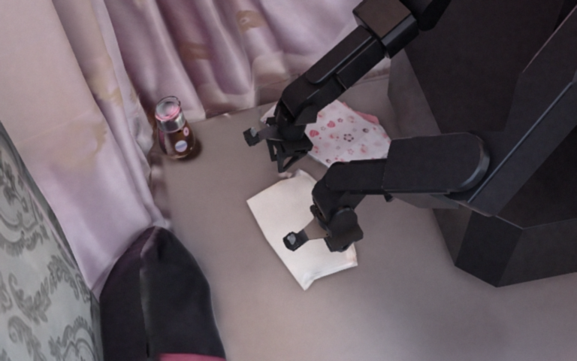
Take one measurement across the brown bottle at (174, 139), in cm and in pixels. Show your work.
Physical span ≈ 8.3 cm
Opposite edges: (159, 144), (193, 134)
Span in pixels = √((193 - 159)² + (144 - 134)²) = 35 px
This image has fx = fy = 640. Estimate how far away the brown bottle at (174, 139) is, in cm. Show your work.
Distance = focal length · physical span / span in pixels = 640 · 8.3 / 35 = 151.8 cm
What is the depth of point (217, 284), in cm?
129.4
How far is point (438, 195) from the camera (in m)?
0.90
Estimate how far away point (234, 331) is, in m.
1.23
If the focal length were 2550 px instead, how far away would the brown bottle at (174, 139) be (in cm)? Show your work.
Distance = focal length · physical span / span in pixels = 2550 · 8.3 / 35 = 604.7 cm
